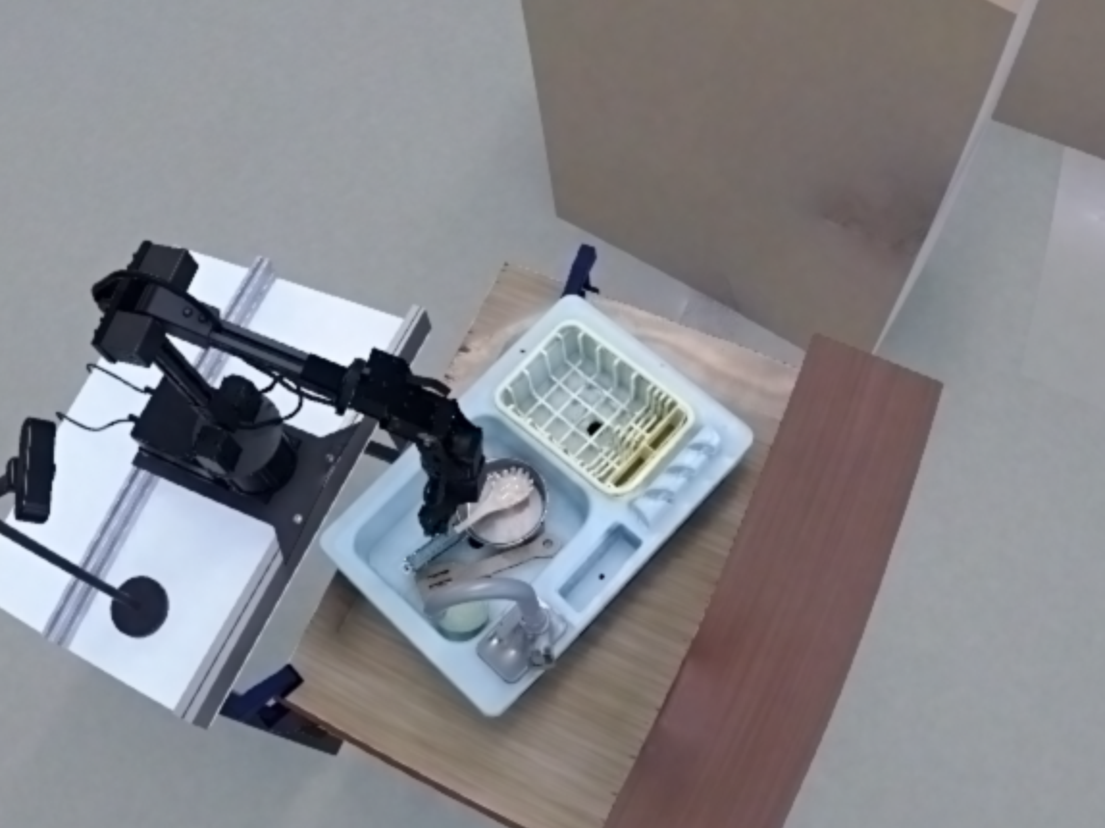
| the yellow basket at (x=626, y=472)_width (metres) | 0.19 |
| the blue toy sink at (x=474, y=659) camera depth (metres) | 0.94 |
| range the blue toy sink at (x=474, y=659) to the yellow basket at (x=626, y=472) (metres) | 0.25 |
